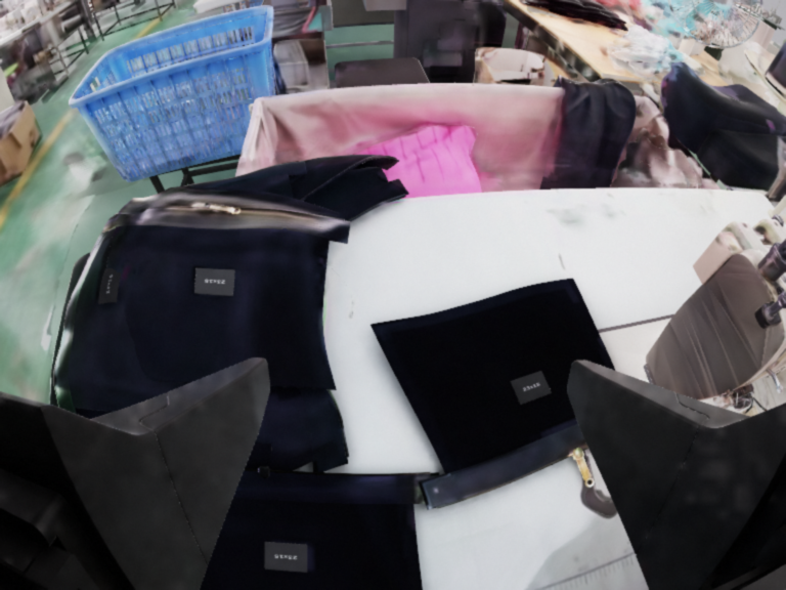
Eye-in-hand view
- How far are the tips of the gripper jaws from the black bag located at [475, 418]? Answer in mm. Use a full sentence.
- Right now, the black bag located at [475, 418] is 263 millimeters from the gripper tips.
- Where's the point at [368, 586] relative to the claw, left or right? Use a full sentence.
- Relative to my fingers, the point at [368, 586] is on my left.
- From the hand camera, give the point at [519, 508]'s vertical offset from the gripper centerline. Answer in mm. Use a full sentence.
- In the gripper frame, the vertical correction needed to align with the point at [519, 508] is 215 millimeters down.
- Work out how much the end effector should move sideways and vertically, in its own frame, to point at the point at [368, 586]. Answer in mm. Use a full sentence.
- In the end effector's frame, pointing the fingers straight at the point at [368, 586] calls for a shift of 28 millimeters left and 248 millimeters down.
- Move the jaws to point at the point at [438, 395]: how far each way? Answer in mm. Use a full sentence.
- The end effector points straight at the point at [438, 395] after shifting 33 millimeters right and 136 millimeters down.
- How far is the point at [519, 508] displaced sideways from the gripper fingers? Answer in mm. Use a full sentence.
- Relative to the jaws, the side-to-side position of the point at [519, 508] is 103 millimeters right.
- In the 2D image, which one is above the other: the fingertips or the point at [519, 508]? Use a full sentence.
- The fingertips appear above the point at [519, 508] in the 2D image.
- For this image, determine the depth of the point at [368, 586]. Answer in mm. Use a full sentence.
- The point at [368, 586] sits 268 millimeters from the camera.
